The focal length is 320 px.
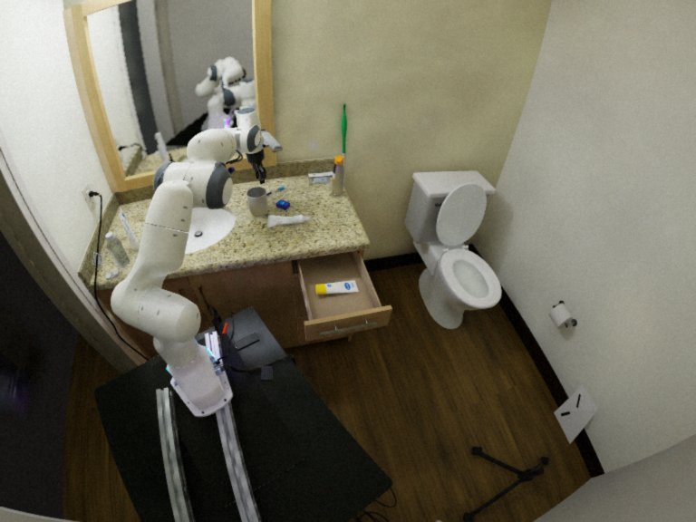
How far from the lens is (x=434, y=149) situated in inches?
65.64

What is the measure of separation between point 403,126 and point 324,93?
0.454m

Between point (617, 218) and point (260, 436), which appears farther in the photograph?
point (617, 218)

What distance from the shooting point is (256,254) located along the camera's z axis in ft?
3.820

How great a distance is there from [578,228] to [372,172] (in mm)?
1177

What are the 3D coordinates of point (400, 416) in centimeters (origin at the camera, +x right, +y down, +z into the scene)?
(28.2, 84.1, 156.6)

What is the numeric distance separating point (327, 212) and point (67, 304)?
1.185 m

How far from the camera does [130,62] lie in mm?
909

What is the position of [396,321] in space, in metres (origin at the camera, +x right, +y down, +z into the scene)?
(0.312, 0.387, 2.003)

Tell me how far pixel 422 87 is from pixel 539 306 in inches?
57.88

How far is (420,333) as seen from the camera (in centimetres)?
194.4

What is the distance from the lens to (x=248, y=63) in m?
1.098

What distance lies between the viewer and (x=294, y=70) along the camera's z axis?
117.8 cm

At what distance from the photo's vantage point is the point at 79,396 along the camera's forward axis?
137.0 cm

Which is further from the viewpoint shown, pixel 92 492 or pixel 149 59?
pixel 92 492

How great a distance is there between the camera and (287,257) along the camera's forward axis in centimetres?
118.8

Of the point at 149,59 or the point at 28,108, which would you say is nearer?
the point at 28,108
